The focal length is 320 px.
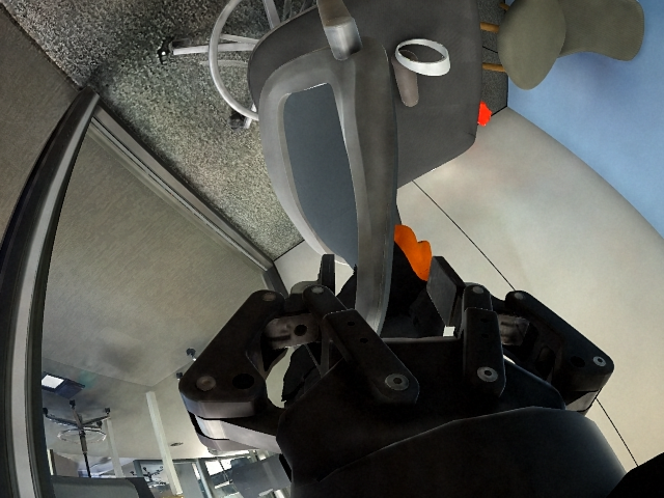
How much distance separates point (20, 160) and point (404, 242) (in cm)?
137.9

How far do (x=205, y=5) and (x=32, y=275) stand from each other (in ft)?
3.192

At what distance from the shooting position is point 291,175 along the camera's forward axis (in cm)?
38.9

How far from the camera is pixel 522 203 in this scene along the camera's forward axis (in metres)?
1.509

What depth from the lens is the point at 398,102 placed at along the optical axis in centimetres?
56.2

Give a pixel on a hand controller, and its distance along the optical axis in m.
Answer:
(402, 68), 0.464 m

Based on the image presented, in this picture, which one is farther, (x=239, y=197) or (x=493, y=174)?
(x=493, y=174)

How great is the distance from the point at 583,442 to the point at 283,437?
0.063m

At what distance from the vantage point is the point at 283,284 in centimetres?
179.5

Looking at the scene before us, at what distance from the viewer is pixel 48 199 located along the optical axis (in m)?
0.430

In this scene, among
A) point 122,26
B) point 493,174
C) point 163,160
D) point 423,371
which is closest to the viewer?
point 423,371

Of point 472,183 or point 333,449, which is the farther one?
point 472,183

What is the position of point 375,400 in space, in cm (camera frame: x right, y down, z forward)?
(1.1, 3.8, 7.3)

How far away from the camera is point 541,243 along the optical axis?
1.379m

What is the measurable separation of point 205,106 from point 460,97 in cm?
91.6

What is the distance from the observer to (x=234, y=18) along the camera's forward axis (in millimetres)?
873

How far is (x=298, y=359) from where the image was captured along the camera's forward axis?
310mm

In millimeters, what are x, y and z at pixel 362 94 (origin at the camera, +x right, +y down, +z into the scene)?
(20, -101, 191)
